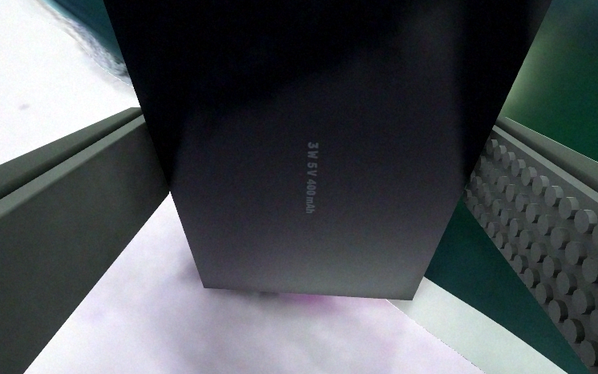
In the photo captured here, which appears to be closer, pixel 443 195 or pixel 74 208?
pixel 74 208

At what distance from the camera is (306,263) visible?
0.122 meters

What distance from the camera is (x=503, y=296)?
0.141m

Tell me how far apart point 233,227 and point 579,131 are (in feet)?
0.549

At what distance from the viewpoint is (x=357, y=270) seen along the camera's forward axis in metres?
0.124

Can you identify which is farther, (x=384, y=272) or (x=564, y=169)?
(x=384, y=272)

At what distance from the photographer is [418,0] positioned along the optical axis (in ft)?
0.206

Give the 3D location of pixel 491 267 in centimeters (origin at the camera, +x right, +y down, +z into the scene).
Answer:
(6.7, 2.8, 14.8)

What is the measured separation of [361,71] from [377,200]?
35mm

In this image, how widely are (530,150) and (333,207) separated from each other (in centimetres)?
4.4

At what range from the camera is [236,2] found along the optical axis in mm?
65

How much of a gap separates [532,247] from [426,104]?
1.18 inches

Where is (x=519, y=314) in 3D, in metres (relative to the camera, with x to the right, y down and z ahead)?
(0.071, 0.041, 0.137)

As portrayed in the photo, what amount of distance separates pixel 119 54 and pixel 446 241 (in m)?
0.192

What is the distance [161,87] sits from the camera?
7.9 centimetres

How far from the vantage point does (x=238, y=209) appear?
0.344 ft

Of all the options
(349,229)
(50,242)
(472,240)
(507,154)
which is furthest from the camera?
(472,240)

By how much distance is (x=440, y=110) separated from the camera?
0.078 m

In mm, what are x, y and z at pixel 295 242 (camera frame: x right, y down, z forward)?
(-1, 15, 114)

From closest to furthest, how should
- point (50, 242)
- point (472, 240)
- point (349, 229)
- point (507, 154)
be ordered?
point (50, 242)
point (507, 154)
point (349, 229)
point (472, 240)

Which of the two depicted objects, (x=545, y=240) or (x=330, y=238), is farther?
(x=330, y=238)

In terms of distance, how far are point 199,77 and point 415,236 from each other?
0.067m

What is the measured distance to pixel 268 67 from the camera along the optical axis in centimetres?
7.3
